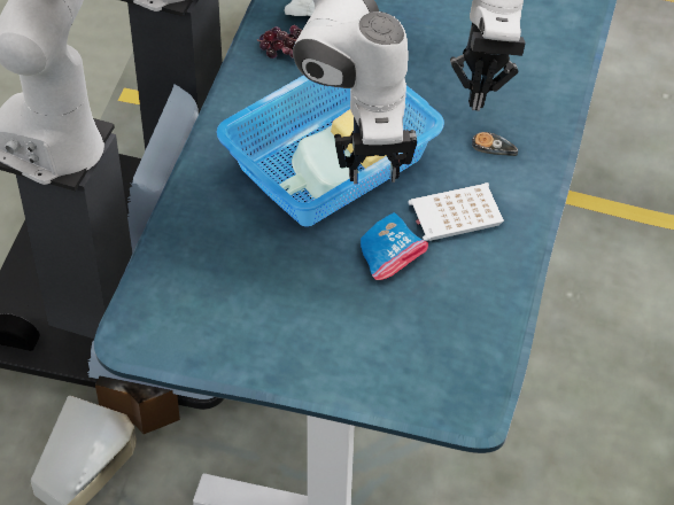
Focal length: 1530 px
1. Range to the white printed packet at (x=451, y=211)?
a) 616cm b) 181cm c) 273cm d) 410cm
c) 273cm
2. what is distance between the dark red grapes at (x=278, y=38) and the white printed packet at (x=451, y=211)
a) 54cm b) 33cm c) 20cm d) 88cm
a) 54cm
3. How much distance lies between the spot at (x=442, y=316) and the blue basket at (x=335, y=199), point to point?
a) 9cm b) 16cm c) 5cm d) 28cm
d) 28cm
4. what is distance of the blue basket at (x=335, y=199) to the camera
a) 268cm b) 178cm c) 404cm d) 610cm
a) 268cm
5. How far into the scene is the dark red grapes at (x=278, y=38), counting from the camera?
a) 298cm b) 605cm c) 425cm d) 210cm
a) 298cm
